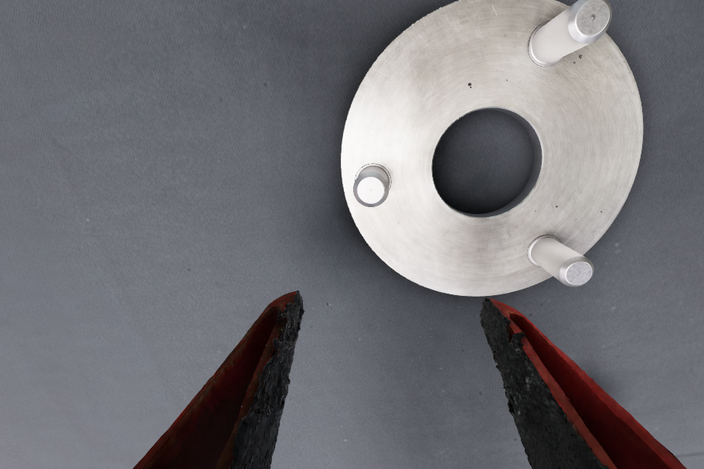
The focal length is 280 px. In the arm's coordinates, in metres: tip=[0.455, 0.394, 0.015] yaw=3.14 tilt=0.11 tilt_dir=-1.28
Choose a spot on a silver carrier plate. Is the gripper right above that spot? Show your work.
Silver carrier plate: at (433, 69)
Where the gripper would land: (389, 259)
Offset right in the picture ≈ 0.016 m
Offset up in the picture ≈ 0.089 m
Picture right, in the arm's axes = (cos(yaw), sin(yaw)) = (cos(3.14), sin(3.14)) = (-1.000, 0.002)
Picture up, in the arm's axes = (-sin(yaw), cos(yaw)) = (-0.002, -1.000)
Move = offset right × picture right + offset up × picture up = 0.016 × (-1.000, 0.002) + 0.089 × (-0.002, -1.000) = (-0.016, -0.089) m
Goal = tip + move = (0.455, 0.394) + (-0.016, -0.089) = (0.439, 0.305) m
Distance to move = √((-0.016)² + (-0.089)²) = 0.090 m
Lined up (within 0.02 m)? 0.090 ≥ 0.02, so no
